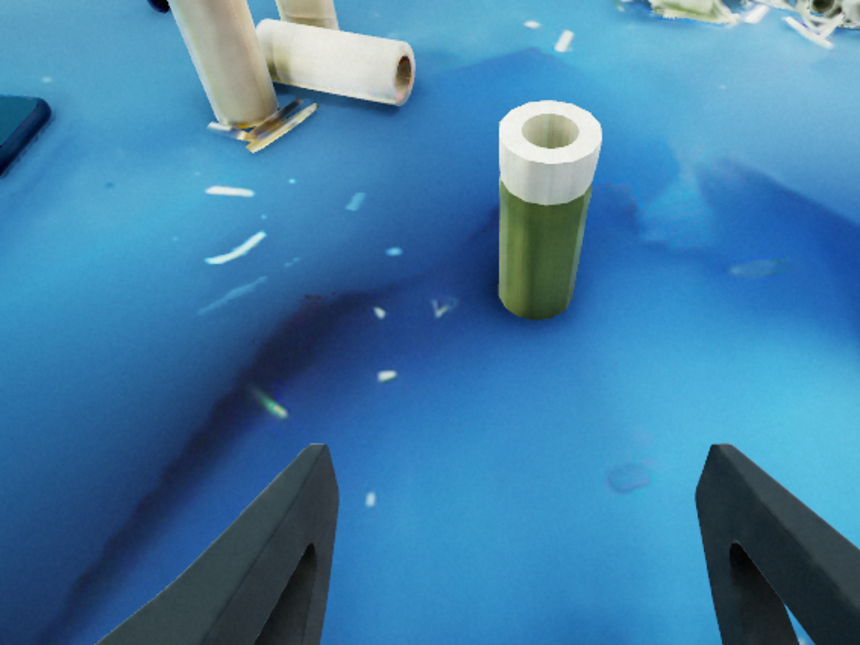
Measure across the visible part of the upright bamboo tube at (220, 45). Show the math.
True span: about 2.8 cm
Opposite edges: (191, 58), (255, 31)
Apparent span = sqrt((255 - 191)^2 + (58 - 31)^2) = 69 px
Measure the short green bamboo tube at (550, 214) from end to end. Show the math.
True span: about 6.8 cm
Opposite edges: (550, 100), (550, 318)
Apparent span = 318 - 100 = 218 px
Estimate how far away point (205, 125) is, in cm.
26.6
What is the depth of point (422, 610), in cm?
14.9
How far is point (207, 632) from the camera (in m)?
0.058
